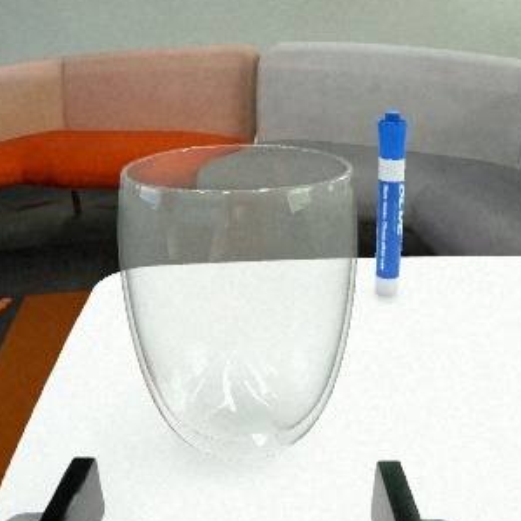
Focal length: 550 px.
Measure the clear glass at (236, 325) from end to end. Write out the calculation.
Actual span ≈ 12.9 cm
Edges: (236, 144), (236, 460)
Span in the image = 460 − 144 = 316 px
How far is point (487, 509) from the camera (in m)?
0.195
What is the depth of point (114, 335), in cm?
31.7
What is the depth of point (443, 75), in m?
1.763
